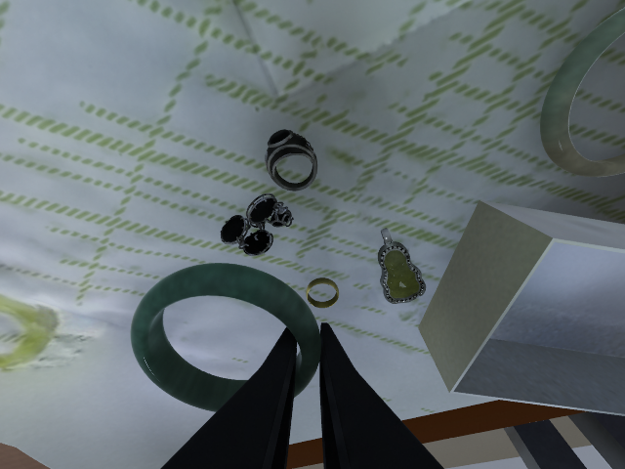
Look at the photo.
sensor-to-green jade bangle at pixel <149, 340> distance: 9.4 cm
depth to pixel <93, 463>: 21.3 cm
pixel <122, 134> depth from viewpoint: 12.3 cm
